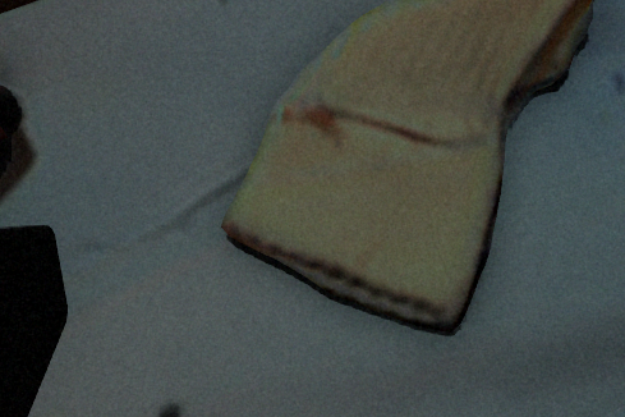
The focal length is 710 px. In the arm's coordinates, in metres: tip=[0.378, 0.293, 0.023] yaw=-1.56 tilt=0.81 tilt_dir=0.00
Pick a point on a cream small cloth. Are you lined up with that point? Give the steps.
Cream small cloth: at (387, 124)
Spot straight below the gripper: (381, 364)
Offset right in the picture ≈ 0.002 m
Offset up in the picture ≈ 0.054 m
Picture right, in the arm's axes = (cos(yaw), sin(yaw)) = (cos(-1.56), sin(-1.56)) = (0.011, -1.000)
Picture up, in the arm's axes = (-sin(yaw), cos(yaw)) = (1.000, 0.011)
Move = offset right × picture right + offset up × picture up = 0.002 × (0.011, -1.000) + 0.054 × (1.000, 0.011) = (0.054, -0.001) m
Goal = tip + move = (0.378, 0.293) + (0.054, -0.001) = (0.432, 0.292) m
Length of the move = √(0.054² + (-0.001)²) = 0.054 m
Lined up (within 0.02 m)? 0.054 ≥ 0.02, so no
